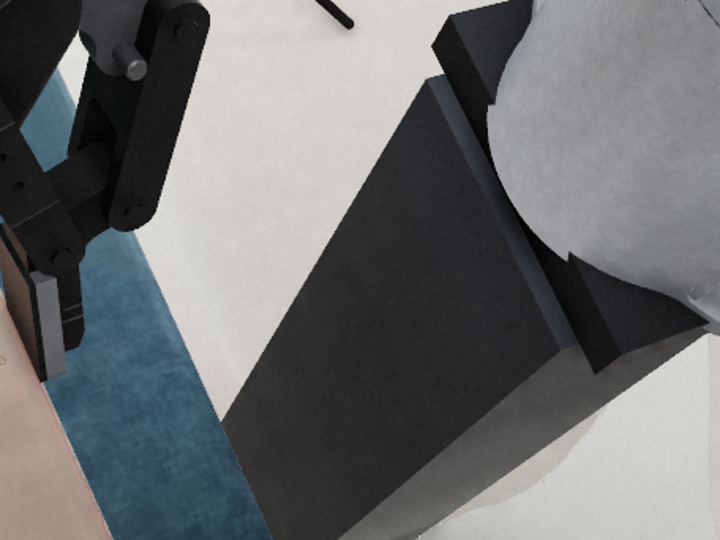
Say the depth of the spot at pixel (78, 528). 305 millimeters.
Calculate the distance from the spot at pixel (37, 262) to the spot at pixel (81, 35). 51 millimeters.
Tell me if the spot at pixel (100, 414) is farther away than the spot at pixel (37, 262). Yes.
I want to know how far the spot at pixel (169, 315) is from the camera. 532 millimeters.
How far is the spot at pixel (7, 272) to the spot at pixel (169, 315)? 221 millimeters.
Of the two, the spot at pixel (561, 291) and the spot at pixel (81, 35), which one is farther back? The spot at pixel (561, 291).
